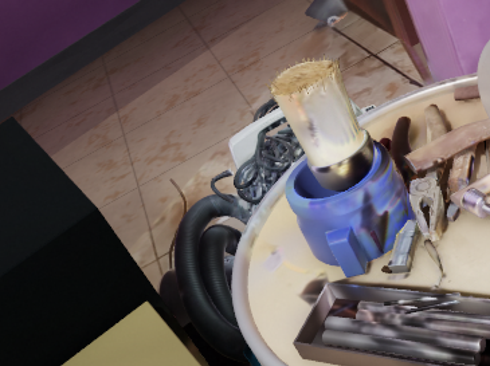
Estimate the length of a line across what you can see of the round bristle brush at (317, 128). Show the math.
Physical size: about 4.8 cm
Opposite edges: (297, 139), (352, 110)
Apparent size = sqrt((352 - 297)^2 + (139 - 110)^2) = 62 px
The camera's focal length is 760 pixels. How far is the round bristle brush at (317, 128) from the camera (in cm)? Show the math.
Distance from the camera = focal length * physical size / apparent size = 760 * 4.8 / 62 = 58.8 cm
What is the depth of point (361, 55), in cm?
226.1
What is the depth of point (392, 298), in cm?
55.1
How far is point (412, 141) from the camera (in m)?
0.72
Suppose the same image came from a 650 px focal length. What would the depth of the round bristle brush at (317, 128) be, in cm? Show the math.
Distance from the camera = focal length * physical size / apparent size = 650 * 4.8 / 62 = 50.3 cm
